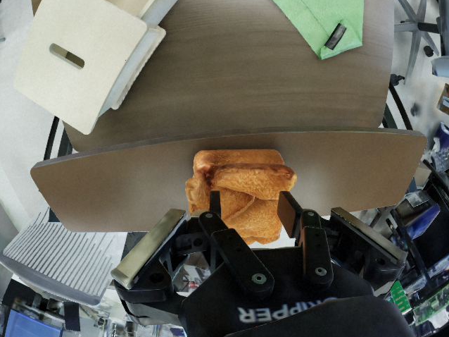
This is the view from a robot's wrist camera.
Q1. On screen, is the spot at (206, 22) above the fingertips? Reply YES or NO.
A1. YES

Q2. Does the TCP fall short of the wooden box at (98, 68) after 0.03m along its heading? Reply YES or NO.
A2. YES

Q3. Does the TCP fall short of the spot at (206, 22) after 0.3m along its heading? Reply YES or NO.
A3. NO

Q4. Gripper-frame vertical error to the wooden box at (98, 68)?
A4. up by 0.123m

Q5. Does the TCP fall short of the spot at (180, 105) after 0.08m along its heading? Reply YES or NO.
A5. YES

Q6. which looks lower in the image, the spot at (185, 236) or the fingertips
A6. the spot at (185, 236)

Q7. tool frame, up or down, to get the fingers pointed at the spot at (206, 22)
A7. up

